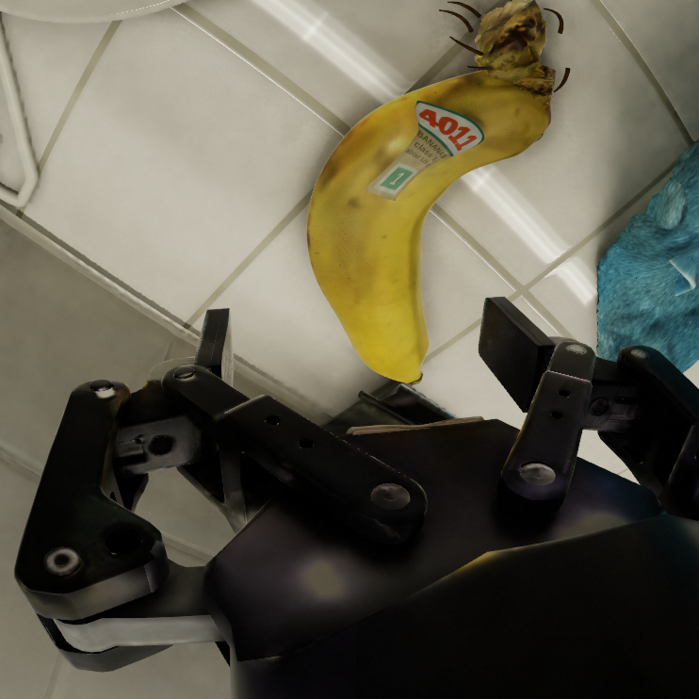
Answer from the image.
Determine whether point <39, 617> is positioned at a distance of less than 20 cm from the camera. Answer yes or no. yes
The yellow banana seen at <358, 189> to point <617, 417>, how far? 12.1 cm
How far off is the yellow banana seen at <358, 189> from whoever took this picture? 18.6 cm
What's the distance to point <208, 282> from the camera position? 25.1 cm
